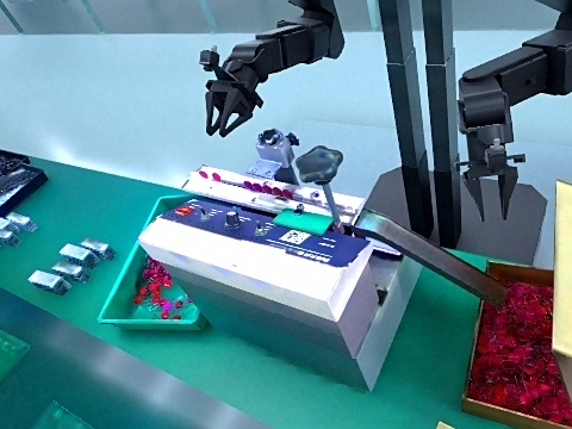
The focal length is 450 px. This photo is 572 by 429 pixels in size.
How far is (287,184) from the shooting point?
2.543ft

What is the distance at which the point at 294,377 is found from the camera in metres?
0.819

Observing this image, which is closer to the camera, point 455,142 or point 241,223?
point 241,223

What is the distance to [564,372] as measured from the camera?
1.611ft

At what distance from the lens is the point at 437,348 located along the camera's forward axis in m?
0.771

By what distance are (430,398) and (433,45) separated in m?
0.711

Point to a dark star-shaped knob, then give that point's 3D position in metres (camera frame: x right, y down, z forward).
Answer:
(309, 168), at (0.031, -0.059, 0.579)

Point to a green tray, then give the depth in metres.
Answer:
[120, 310], 1.024 metres

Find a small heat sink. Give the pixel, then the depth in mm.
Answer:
[100,250], 1158 mm

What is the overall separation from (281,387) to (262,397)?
38 millimetres

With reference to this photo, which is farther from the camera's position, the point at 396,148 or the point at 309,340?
the point at 396,148

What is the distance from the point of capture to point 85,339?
62.2 cm

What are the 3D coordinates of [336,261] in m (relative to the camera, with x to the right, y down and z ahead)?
(0.066, 0.061, 0.582)

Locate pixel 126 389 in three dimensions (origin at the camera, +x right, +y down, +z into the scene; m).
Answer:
(-0.188, 0.208, 0.549)

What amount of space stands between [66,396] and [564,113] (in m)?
2.275

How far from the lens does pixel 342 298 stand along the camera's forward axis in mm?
576

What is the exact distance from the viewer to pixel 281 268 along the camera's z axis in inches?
23.45

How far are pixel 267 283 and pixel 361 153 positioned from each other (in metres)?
1.790

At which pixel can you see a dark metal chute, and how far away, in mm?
[472,275], 675 mm

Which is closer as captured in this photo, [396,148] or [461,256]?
[461,256]

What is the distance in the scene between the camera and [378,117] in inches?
96.23
